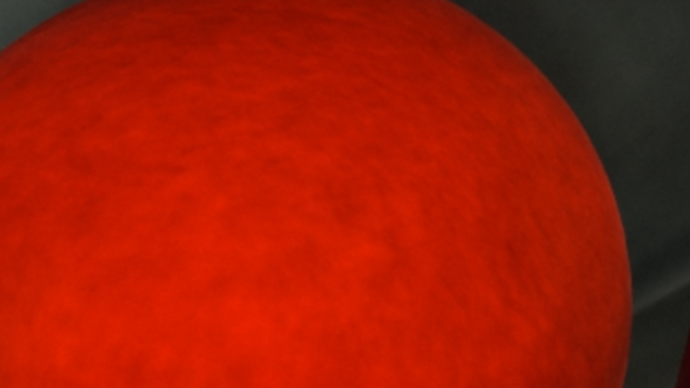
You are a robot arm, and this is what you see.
Is the red plush apple at (129, 297) in excess of 14 cm from the lens?
no
How far apart are the red plush apple at (129, 297) and the spot at pixel (312, 158) in real space, point to point in cm? Round it. Digits only.
2
What's the distance to the spot at pixel (22, 110) from the camera position in cm? Round it. Digits only.
12
Determine whether the spot at pixel (465, 30) or the spot at pixel (420, 290) is closer to the camera.
spot at pixel (420, 290)
